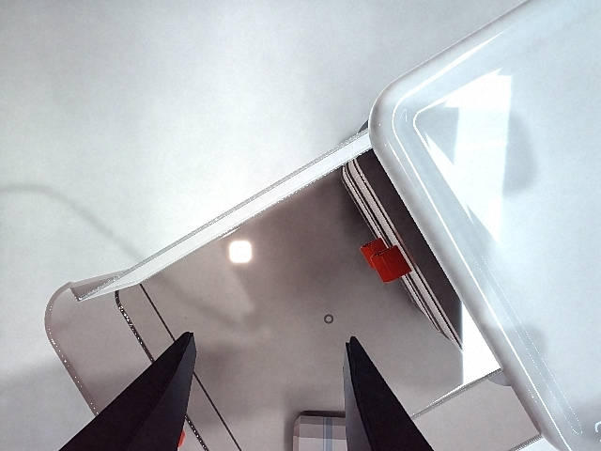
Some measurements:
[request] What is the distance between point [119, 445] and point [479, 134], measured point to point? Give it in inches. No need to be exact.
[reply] approx. 5 inches
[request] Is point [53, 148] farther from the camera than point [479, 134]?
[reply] yes
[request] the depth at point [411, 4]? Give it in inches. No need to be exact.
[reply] approx. 10 inches
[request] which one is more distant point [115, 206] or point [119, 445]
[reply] point [115, 206]
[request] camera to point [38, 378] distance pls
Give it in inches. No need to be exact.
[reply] approx. 11 inches
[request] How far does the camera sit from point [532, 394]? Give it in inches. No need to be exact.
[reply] approx. 4 inches
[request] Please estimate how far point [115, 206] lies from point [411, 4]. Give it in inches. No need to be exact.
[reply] approx. 10 inches
